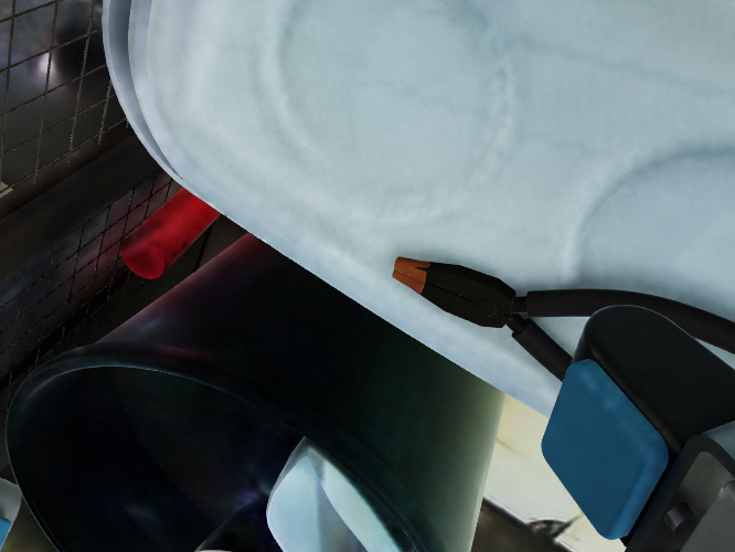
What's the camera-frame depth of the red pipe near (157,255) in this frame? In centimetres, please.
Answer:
106.1 cm
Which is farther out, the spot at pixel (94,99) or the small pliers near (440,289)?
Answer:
The spot at pixel (94,99)
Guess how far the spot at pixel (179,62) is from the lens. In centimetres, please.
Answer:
22.8 cm
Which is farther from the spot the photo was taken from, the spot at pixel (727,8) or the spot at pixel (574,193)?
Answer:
The spot at pixel (574,193)
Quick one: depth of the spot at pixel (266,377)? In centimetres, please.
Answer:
83.0 cm
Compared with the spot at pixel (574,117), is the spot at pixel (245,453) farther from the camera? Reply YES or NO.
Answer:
YES
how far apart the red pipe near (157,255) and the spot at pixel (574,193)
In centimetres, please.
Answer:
92.8 cm
